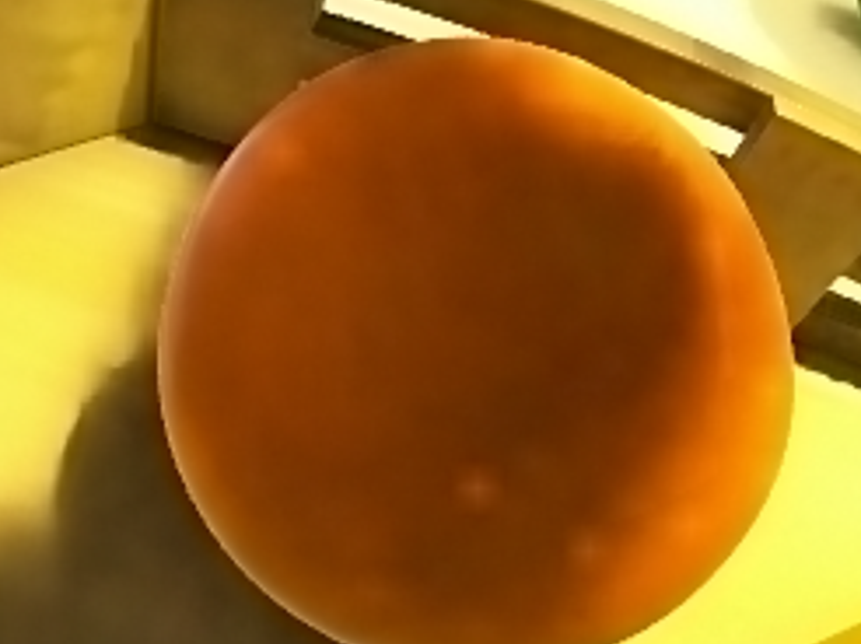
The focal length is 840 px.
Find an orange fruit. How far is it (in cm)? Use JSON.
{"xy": [474, 446], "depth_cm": 6.2}
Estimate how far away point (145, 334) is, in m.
0.12
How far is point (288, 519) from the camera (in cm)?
6.7
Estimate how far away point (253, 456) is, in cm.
6.7
